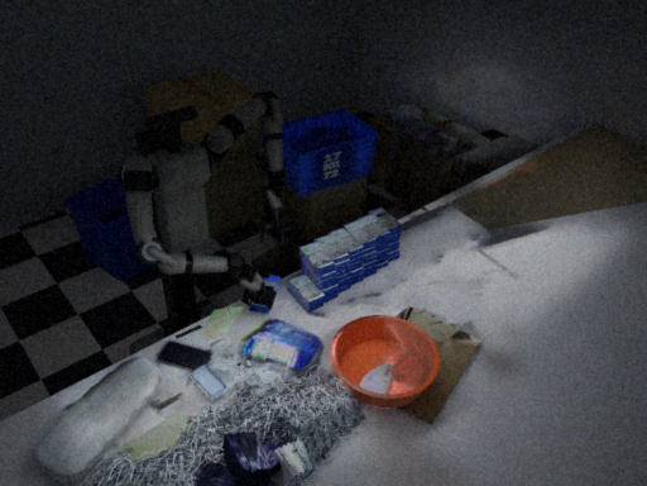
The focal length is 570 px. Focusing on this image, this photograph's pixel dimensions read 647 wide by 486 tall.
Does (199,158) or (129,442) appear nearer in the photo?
(129,442)

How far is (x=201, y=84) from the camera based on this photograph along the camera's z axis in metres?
3.40

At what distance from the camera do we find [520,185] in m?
2.90

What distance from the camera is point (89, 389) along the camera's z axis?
176.1 centimetres

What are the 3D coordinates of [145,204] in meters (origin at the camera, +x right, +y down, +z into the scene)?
(-0.556, -0.121, 1.799)

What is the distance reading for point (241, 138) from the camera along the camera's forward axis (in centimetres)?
335.9

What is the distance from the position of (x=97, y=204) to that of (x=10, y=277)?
0.63m

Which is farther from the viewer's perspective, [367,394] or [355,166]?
[355,166]

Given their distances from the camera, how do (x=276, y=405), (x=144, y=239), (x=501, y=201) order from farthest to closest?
(x=501, y=201)
(x=144, y=239)
(x=276, y=405)

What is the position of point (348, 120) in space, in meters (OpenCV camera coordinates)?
(0.156, -0.771, 3.632)

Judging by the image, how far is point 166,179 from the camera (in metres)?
1.92

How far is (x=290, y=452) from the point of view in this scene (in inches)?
59.83

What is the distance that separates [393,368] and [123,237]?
1.83m

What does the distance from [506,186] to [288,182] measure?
1.24 metres

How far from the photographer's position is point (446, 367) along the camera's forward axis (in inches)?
76.28

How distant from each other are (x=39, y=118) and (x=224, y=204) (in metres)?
1.18

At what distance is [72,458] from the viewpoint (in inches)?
61.79
